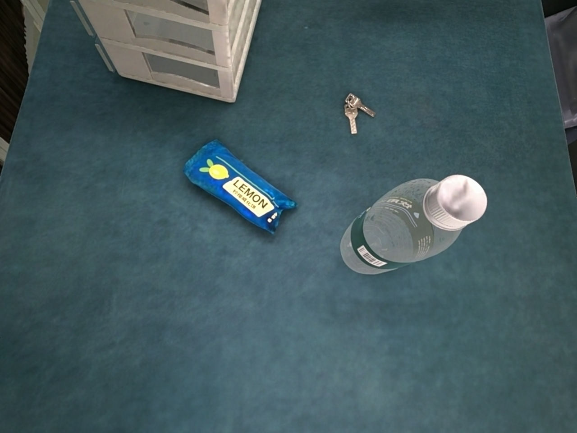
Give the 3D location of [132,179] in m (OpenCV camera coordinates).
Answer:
(-0.180, -0.042, 0.474)

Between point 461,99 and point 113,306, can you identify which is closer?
point 113,306

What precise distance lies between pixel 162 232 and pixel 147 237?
17mm

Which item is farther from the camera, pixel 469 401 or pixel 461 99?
pixel 461 99

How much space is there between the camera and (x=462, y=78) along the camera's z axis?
56.8 cm

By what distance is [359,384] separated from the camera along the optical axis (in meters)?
0.43

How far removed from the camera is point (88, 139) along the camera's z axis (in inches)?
19.03

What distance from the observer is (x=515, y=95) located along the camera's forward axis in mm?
568

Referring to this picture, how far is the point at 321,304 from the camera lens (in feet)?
1.48

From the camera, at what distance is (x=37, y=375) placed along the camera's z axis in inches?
15.85

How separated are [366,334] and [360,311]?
0.03 m

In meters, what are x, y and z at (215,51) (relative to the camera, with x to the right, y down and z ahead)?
(-0.077, -0.174, 0.433)

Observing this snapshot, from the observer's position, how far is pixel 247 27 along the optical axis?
547mm

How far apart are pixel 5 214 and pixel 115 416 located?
0.25m

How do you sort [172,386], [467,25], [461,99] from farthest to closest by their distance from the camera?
[467,25]
[461,99]
[172,386]

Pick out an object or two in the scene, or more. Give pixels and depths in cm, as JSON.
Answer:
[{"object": "silver keys", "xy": [356, 101], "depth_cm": 53.2}, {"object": "blue cookie packet", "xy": [233, 183], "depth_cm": 45.5}]

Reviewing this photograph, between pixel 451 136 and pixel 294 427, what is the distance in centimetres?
39.8

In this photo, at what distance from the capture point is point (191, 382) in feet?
1.36
